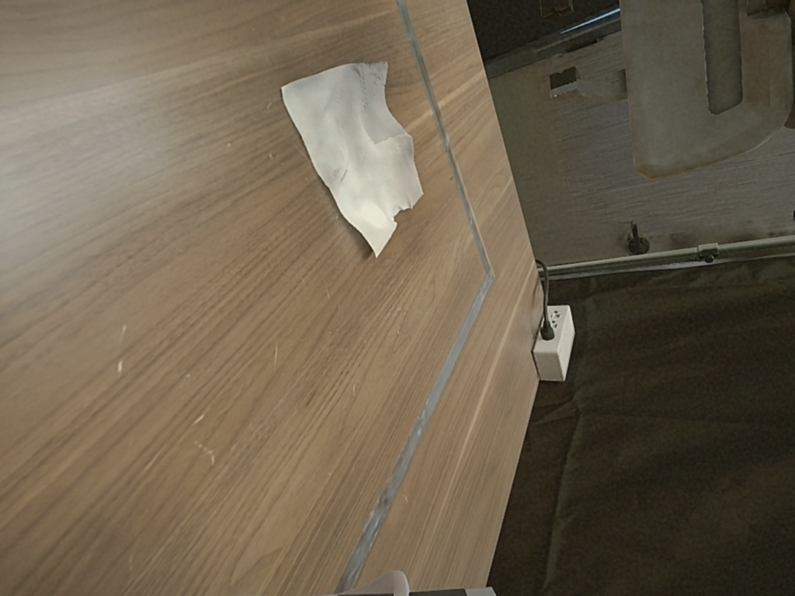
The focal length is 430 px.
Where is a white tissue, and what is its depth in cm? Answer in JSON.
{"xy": [346, 111], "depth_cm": 37.5}
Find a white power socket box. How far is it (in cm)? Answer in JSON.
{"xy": [550, 356], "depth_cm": 74.9}
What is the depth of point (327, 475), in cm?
32.6
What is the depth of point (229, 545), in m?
0.255
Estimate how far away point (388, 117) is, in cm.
41.1
